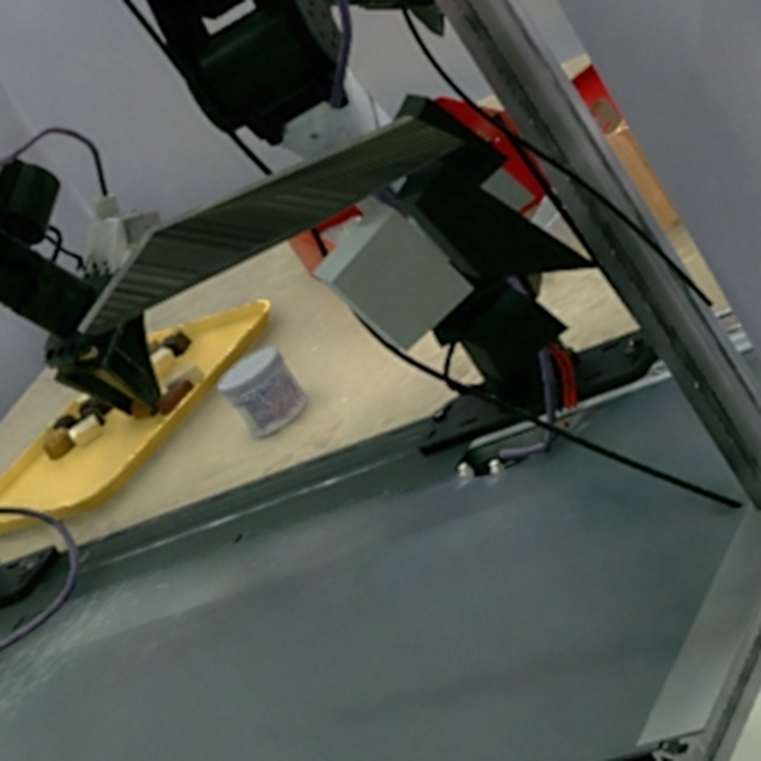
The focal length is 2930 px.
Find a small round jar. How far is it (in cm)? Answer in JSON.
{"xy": [284, 390], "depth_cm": 238.7}
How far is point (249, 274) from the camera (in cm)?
283.0
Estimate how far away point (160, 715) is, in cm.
200.4
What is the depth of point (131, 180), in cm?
316.5
